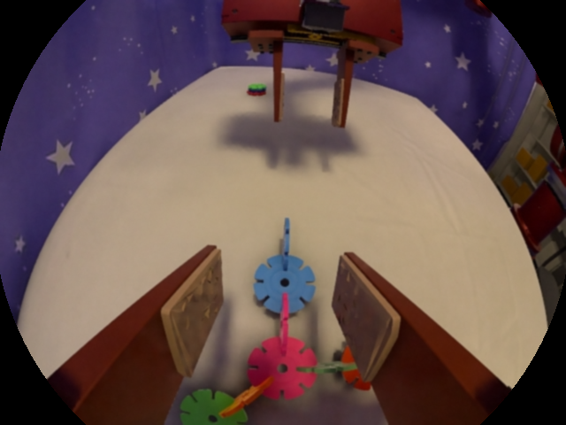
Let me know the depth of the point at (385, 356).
approximately 3.2 centimeters
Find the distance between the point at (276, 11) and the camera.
approximately 9.1 centimeters
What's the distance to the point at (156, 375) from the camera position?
approximately 2.3 centimeters
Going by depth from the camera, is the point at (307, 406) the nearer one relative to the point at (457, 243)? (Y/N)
Y
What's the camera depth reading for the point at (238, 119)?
approximately 24.3 centimeters
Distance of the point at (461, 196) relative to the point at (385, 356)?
approximately 26.2 centimeters
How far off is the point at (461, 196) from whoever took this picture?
approximately 18.4 centimeters
